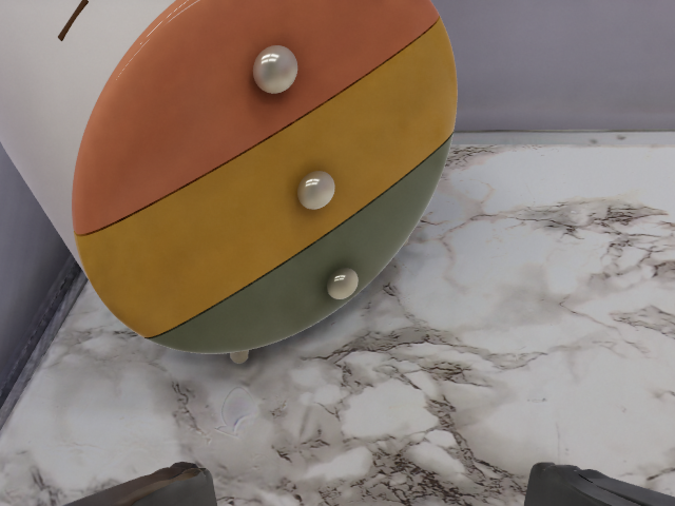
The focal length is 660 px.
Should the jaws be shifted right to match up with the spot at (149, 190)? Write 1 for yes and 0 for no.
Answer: 0
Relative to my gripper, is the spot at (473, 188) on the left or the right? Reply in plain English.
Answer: Right, that's it.
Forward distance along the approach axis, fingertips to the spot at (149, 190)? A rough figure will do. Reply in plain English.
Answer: 21cm along the approach axis.
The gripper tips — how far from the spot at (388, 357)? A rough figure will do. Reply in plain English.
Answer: approx 35cm
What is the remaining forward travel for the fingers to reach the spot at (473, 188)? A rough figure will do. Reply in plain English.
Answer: About 41cm, forward only.
